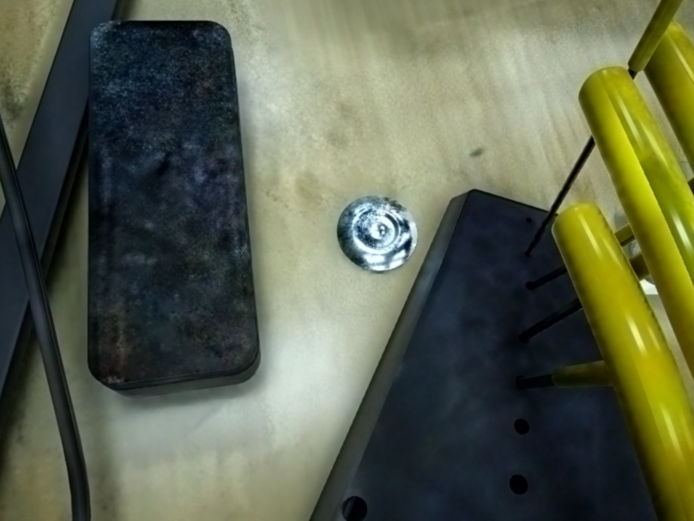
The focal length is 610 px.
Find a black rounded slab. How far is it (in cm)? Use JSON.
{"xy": [182, 180], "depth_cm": 19.9}
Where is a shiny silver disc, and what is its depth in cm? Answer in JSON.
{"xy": [363, 231], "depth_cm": 23.5}
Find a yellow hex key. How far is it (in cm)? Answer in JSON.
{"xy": [657, 401], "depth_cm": 11.5}
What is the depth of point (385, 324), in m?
0.226
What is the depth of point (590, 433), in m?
0.198
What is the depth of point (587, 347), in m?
0.215
